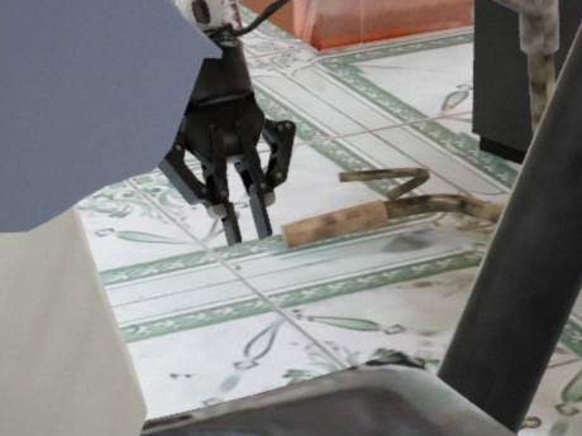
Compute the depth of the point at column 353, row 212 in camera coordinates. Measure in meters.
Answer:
Approximately 2.14 m
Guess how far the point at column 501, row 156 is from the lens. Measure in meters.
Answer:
Approximately 2.37 m
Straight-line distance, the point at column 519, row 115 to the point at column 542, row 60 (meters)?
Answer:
Approximately 0.37 m
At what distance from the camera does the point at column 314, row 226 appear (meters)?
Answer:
Approximately 2.13 m
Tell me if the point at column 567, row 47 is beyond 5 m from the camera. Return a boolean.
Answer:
False
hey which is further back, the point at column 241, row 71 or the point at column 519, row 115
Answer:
The point at column 519, row 115
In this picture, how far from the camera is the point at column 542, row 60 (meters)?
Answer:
Approximately 1.95 m
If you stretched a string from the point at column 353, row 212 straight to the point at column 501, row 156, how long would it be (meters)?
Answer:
Approximately 0.29 m
